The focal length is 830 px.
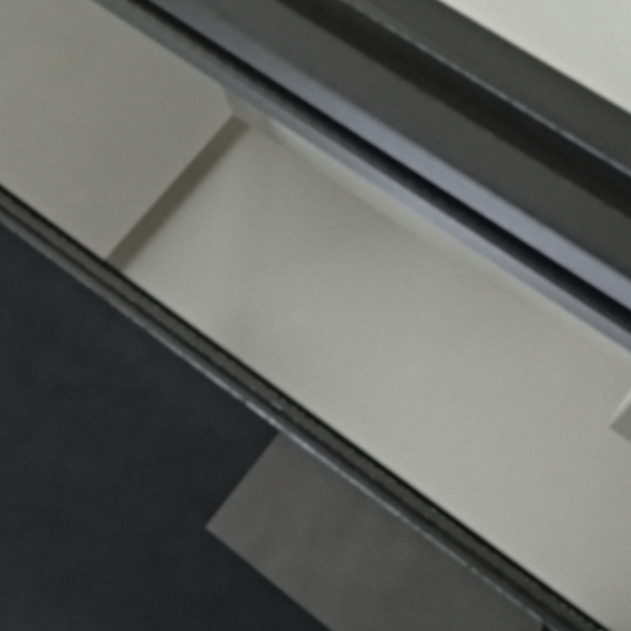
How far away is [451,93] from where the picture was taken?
11.4 cm

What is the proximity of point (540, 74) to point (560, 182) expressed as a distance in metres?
0.016

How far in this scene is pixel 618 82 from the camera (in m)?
1.849

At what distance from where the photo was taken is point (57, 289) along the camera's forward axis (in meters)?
0.830

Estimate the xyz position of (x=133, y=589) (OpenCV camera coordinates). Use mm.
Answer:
(-157, 239, 725)

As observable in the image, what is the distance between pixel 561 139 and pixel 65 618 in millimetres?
712

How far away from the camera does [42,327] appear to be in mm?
824

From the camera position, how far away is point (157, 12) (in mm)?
136

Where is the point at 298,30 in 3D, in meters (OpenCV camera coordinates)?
(-0.002, -0.037, 0.113)

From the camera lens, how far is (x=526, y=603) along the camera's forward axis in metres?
0.632

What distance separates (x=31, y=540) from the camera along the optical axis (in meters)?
0.748

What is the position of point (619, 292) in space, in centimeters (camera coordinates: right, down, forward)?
(3.8, -0.3, 9.9)

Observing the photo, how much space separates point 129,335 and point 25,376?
4.05 inches

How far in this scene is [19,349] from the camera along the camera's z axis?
0.818 meters

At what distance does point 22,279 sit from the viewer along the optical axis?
0.838 m
